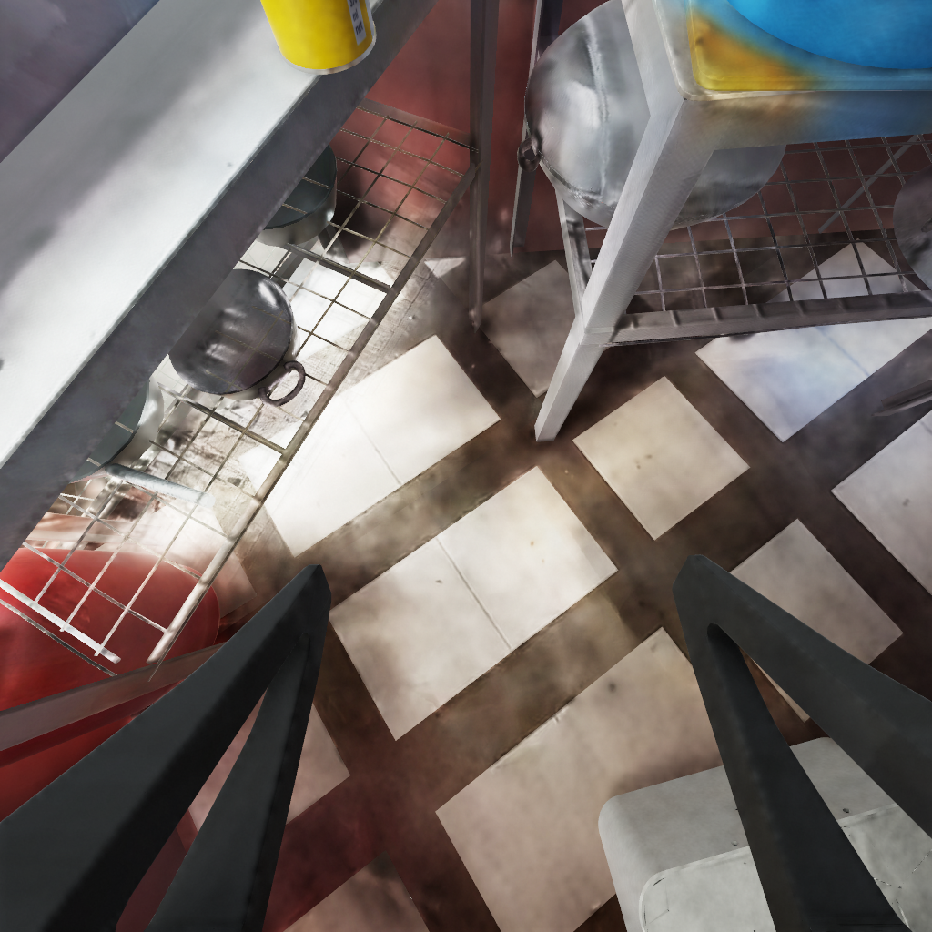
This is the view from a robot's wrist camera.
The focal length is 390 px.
What's the sideways correction so the jaws line up with the cutting board at (733,51)? Report lengths in cm. Return JSON. Count right as positive. -> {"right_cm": 16.7}
you're the gripper. is point (736,8) less than 26 cm from your fingertips? Return JSON. -> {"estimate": false}
Relative to the TCP, is point (693,72) off to the right? Return JSON. -> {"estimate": true}
side-to-side offset of point (835,42) from fingertips
Report lengths in cm. Return JSON. Count right as positive. -> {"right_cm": 22.0}
By how much should the gripper move forward to bring its tips level with the cutting board at (733,51)? Report lengths in cm. Return JSON. -> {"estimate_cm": 30.8}
What is the remaining forward travel for the fingers to reach point (693,72)? Report lengths in cm. Return JSON. -> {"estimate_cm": 30.5}
how far away is point (835,42) from the camera in this shot
Report lengths in cm. Return JSON. -> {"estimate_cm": 24.1}
